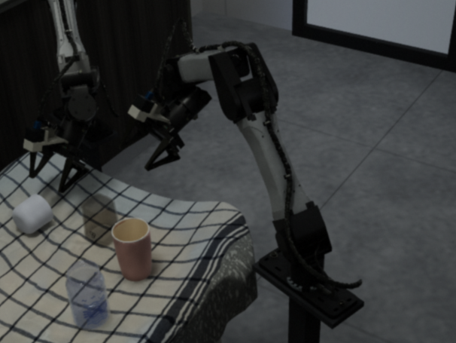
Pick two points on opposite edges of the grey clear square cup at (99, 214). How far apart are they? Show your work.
True span ~ 11.5 cm
Edge pixels: (97, 193), (104, 247)
Apparent span = sqrt((104 - 97)**2 + (247 - 193)**2) = 54 px
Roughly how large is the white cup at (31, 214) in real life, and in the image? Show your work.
True span ~ 8.3 cm
Edge pixels: (16, 225), (48, 203)
Apparent span = sqrt((48 - 16)**2 + (225 - 203)**2) = 39 px
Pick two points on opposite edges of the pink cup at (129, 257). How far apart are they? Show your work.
True span ~ 6.6 cm
Edge pixels: (118, 260), (151, 254)
Apparent span = sqrt((151 - 118)**2 + (260 - 254)**2) = 34 px
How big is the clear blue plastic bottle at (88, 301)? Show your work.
True span ~ 13.0 cm
Edge pixels: (80, 260), (94, 329)
Apparent span = sqrt((94 - 80)**2 + (329 - 260)**2) = 70 px
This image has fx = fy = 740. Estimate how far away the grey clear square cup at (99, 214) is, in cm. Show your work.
Depth = focal length * true span / apparent span = 740 * 11.5 / 54 = 157.6 cm
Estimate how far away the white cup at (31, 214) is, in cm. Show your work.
Depth = focal length * true span / apparent span = 740 * 8.3 / 39 = 157.5 cm
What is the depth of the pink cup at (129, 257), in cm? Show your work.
Depth = focal length * true span / apparent span = 740 * 6.6 / 34 = 143.6 cm
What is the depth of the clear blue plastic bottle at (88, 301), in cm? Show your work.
Depth = focal length * true span / apparent span = 740 * 13.0 / 70 = 137.4 cm
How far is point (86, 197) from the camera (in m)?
1.66
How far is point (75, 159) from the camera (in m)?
1.54
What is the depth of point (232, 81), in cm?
131.7
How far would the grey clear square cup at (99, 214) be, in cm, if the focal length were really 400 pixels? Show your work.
Depth = focal length * true span / apparent span = 400 * 11.5 / 54 = 85.2 cm
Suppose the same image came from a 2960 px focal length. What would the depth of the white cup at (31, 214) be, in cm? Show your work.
Depth = focal length * true span / apparent span = 2960 * 8.3 / 39 = 629.9 cm
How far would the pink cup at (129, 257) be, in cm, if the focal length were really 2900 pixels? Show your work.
Depth = focal length * true span / apparent span = 2900 * 6.6 / 34 = 562.9 cm
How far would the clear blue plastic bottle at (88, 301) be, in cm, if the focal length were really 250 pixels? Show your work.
Depth = focal length * true span / apparent span = 250 * 13.0 / 70 = 46.4 cm
